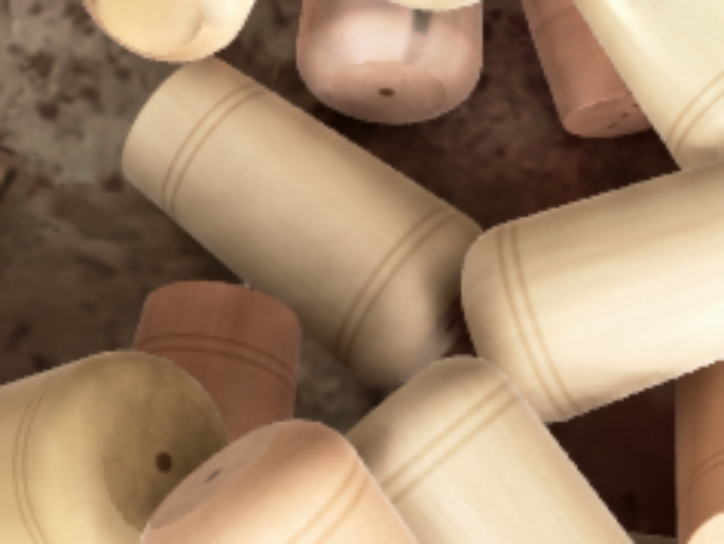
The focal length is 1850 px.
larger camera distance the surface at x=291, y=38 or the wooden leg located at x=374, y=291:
surface at x=291, y=38
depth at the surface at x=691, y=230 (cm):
57.0
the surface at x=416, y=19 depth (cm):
64.9
